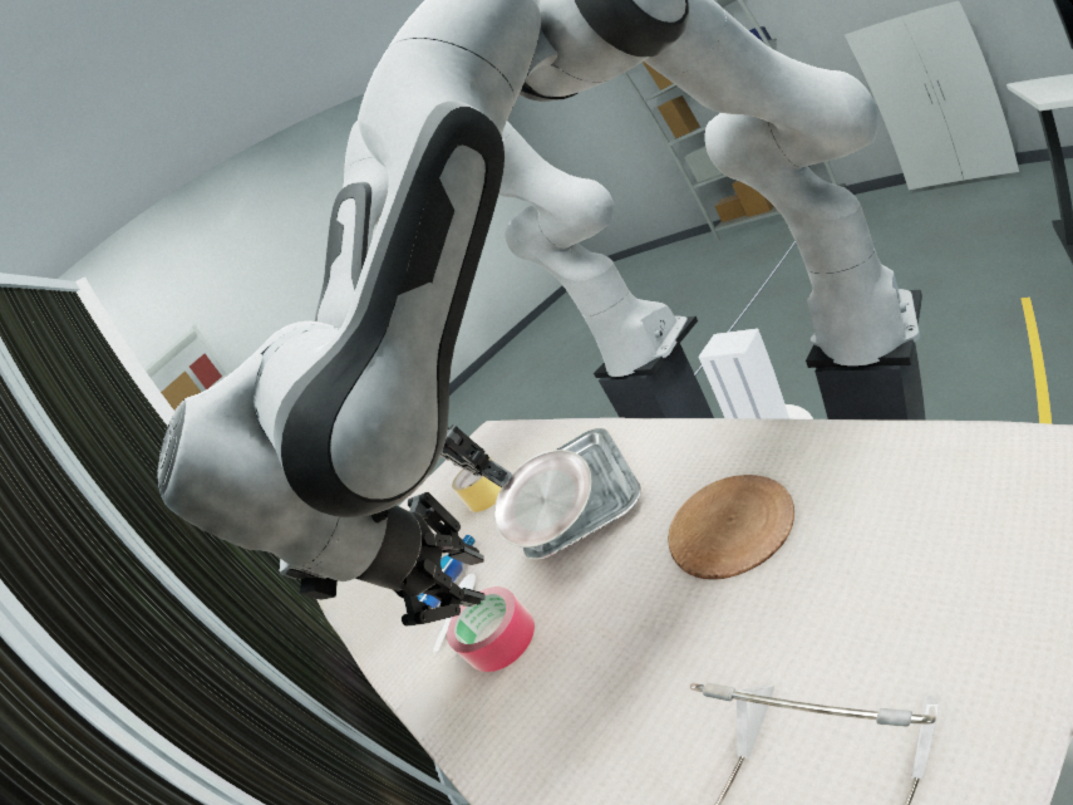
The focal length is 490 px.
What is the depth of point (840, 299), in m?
0.538
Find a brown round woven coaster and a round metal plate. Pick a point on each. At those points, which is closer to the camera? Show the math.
Brown round woven coaster: pixel (731, 529), depth ≈ 50.5 cm
Round metal plate: pixel (533, 495), depth ≈ 63.0 cm
Depths: 50.5 < 63.0
Closer to the camera: brown round woven coaster
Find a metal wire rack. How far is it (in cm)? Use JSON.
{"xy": [756, 701], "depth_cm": 21.6}
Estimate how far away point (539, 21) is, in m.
0.292
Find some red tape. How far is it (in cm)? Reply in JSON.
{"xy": [507, 649], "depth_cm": 53.2}
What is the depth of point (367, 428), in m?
0.235
